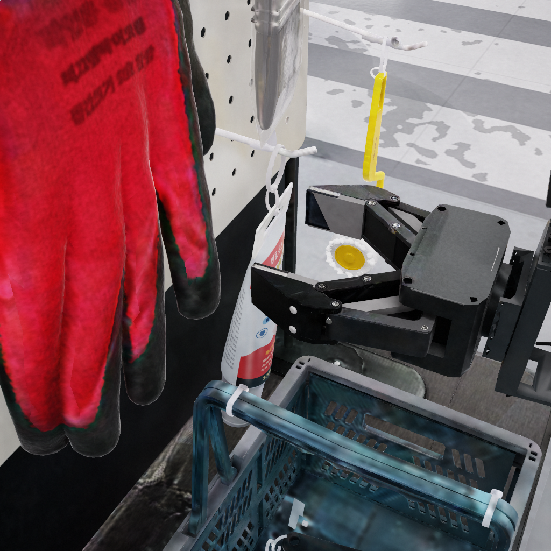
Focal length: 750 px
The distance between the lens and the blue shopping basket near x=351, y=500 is 26.8 in.
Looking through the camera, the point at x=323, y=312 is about 15.3 in away.
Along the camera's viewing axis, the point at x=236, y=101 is 20.4 in out.
